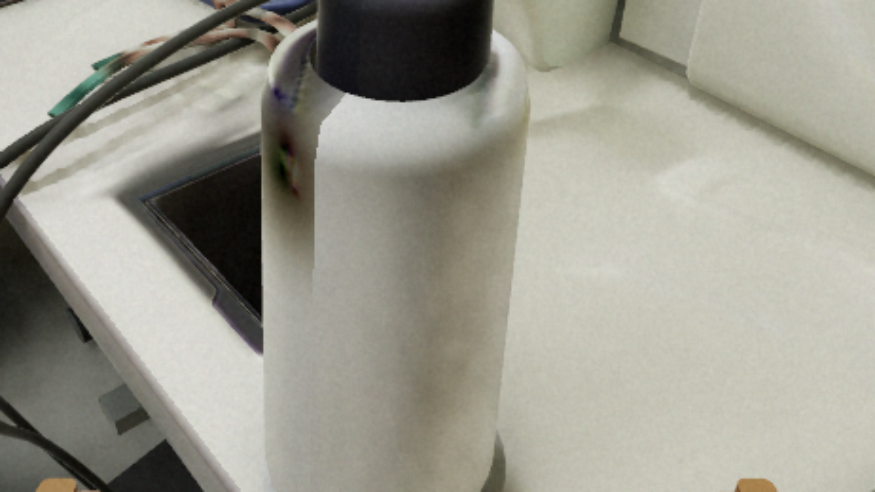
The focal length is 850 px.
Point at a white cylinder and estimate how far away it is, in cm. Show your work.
Location: (349, 404)
Opposite edges: (261, 258), (515, 258)
Apparent span = 515 − 261 = 254 px
Actual span ≈ 4.2 cm
Distance from the camera = focal length × actual span / apparent span = 850 × 4.2 / 254 = 14.1 cm
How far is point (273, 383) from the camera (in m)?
0.161
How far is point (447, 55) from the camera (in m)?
0.119
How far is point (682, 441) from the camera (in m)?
0.203
